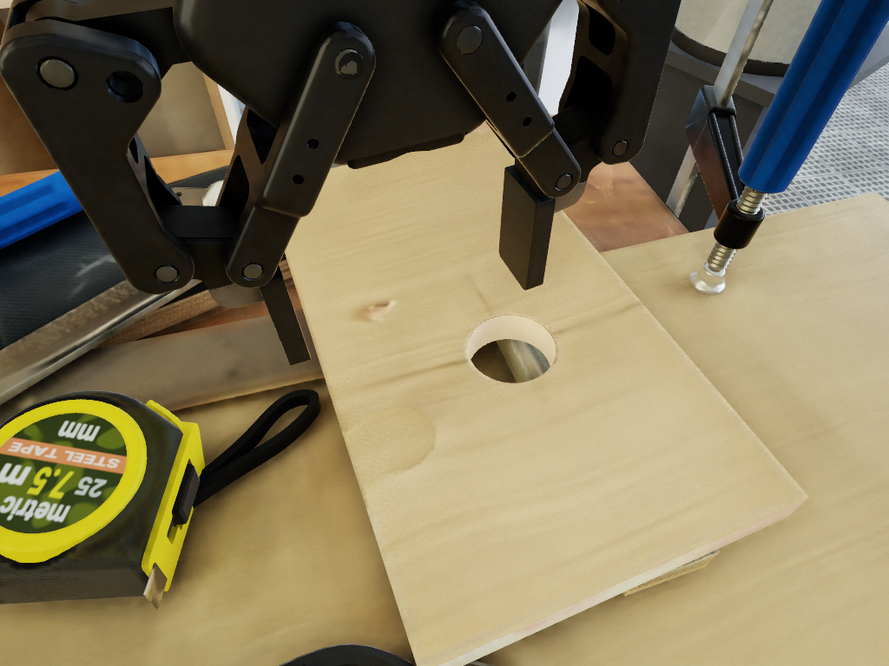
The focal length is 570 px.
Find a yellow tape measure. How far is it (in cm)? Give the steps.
Position in the image: (67, 453)
Edge pixels: (160, 405), (160, 600)
Apparent size = 600 − 405 = 195 px
Real size ≈ 6.5 cm
Distance from the camera = focal length × real size ÷ apparent size = 570 × 6.5 ÷ 195 = 19.0 cm
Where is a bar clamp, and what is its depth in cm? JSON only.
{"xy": [735, 199], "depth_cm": 28.5}
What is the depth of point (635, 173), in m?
0.42
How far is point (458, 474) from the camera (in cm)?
20.6
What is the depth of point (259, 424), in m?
0.24
